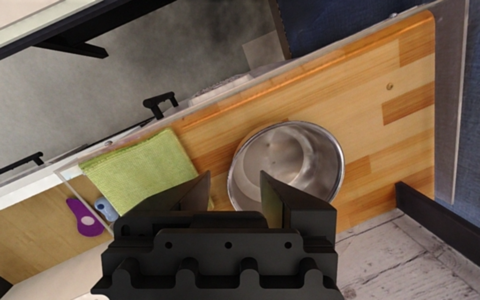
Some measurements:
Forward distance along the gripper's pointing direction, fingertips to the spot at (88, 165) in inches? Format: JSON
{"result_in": 1.2}

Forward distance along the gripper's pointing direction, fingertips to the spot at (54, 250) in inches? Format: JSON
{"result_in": 6.3}

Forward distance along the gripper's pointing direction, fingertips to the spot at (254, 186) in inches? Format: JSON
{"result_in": 2.8}

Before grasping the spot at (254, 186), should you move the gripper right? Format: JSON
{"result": true}

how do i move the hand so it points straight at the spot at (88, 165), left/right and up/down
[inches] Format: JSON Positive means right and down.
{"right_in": -5.8, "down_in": -0.2}

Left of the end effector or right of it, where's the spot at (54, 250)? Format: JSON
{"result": "left"}

